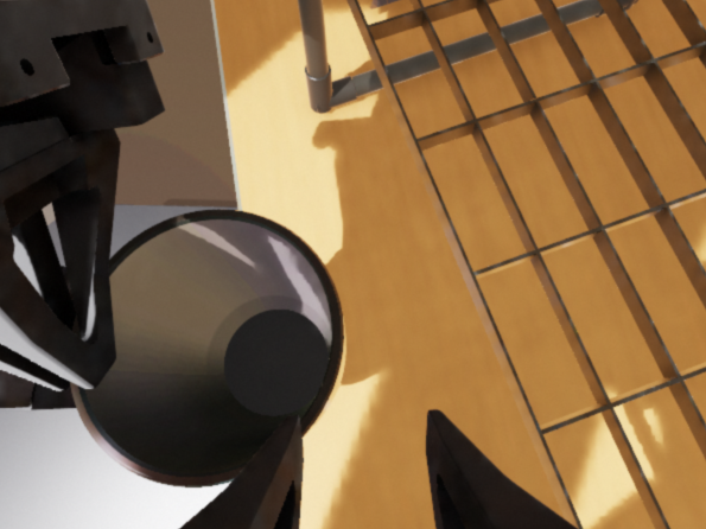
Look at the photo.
- Which one's nearer, point (67, 19) or point (228, 341)?
- point (67, 19)
- Of point (49, 259) and point (490, 503), which sits deeper in the scene?
- point (49, 259)
- Let me know the depth of point (544, 29).
- about 33.4 cm
- how far away is point (160, 504) from the camera in this shot
- about 69.8 cm
